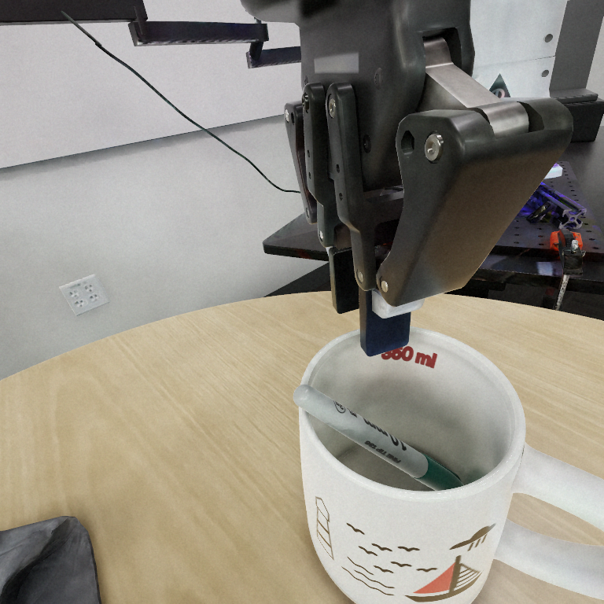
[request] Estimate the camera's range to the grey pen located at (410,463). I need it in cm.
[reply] The grey pen located at (410,463) sits about 15.6 centimeters away.
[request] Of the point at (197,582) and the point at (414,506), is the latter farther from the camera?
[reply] No.
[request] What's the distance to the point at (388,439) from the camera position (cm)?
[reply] Depth: 14.9 centimeters.
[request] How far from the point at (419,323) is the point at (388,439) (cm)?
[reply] About 20.7 centimeters.
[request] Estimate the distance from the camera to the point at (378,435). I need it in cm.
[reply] Looks like 14.5 centimeters.
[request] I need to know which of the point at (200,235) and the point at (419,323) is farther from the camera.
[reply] The point at (200,235), I'd say.
